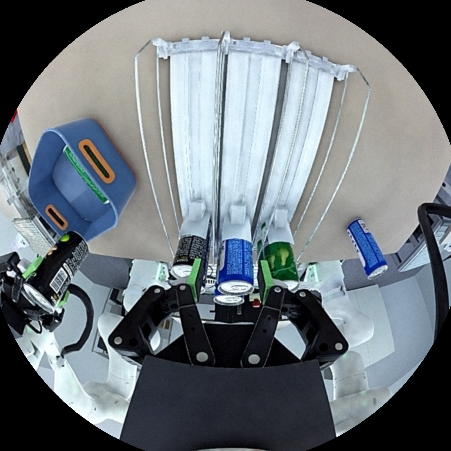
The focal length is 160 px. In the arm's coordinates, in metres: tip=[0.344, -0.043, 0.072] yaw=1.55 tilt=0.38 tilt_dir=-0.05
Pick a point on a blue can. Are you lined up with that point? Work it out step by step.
Blue can: pixel (229, 276)
Spot straight below the gripper: (233, 187)
Gap right in the picture ≈ -0.002 m
Gap up in the picture ≈ -0.057 m
Picture right, in the arm's axes = (cos(yaw), sin(yaw)) = (cos(1.55), sin(1.55)) = (0.021, 1.000)
Picture up, in the arm's axes = (-sin(yaw), cos(yaw)) = (-1.000, 0.021)
Move = gap right × picture right + gap up × picture up = -0.002 × (0.021, 1.000) + (-0.057) × (-1.000, 0.021) = (0.057, -0.003) m
New position = tip + move = (0.344, -0.043) + (0.057, -0.003) = (0.401, -0.046) m
Length of the move = √(0.057² + (-0.003)²) = 0.057 m
Lined up (within 0.02 m)? 0.057 ≥ 0.02, so no
